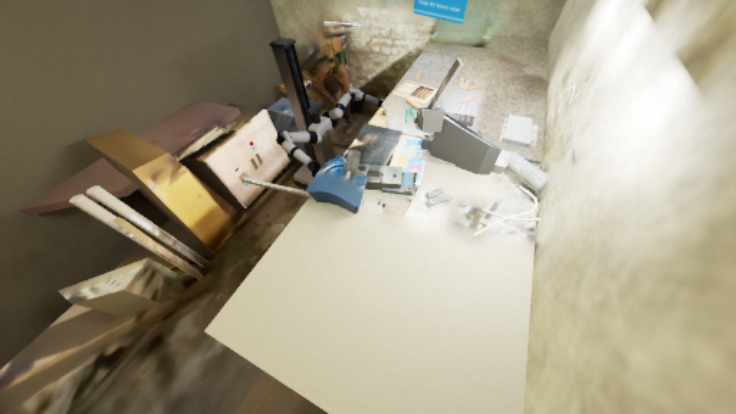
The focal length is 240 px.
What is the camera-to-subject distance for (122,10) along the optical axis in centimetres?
154.9

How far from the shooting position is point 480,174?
1107 mm

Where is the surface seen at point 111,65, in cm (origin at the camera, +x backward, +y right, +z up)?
(-157.8, -170.1, 93.8)

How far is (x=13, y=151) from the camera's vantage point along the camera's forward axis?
1.34 meters

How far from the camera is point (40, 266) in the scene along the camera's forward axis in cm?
157.3

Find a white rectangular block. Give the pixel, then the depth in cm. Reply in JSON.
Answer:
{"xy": [522, 125], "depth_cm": 124.2}

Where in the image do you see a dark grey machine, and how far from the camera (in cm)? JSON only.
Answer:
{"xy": [456, 143], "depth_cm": 105.6}

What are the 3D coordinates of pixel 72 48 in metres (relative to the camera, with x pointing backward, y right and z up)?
(-1.413, -1.753, 0.942)

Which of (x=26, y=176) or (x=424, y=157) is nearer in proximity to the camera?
(x=424, y=157)

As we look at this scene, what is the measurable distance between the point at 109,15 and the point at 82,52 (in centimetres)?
29.6

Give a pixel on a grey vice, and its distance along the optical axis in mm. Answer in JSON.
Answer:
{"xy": [403, 186], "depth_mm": 1062}

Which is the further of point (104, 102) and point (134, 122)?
point (134, 122)

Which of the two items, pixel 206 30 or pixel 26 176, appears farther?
pixel 206 30

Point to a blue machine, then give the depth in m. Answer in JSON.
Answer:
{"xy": [345, 189], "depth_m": 0.971}

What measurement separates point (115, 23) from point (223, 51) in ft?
2.50

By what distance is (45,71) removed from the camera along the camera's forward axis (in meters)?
1.35

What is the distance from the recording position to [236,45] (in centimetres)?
228.5

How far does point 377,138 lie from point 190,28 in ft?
6.34

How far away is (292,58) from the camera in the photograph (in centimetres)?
155.1

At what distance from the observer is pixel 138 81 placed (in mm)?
1726

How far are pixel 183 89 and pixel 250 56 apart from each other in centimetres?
80.4

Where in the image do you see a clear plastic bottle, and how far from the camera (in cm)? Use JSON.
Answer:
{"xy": [518, 166], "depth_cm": 103.7}
